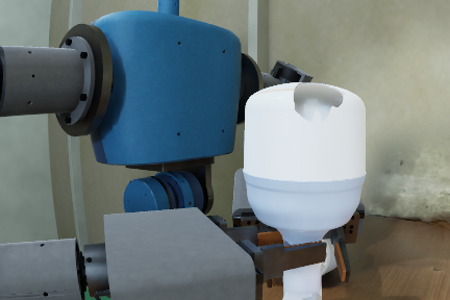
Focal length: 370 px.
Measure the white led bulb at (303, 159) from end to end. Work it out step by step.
True span ≈ 13.0 cm
Edges: (303, 82), (305, 242)
Apparent span = √((305 - 303)² + (242 - 82)²) = 160 px
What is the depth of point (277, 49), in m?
1.070
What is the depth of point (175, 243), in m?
0.227
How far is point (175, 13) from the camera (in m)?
0.581
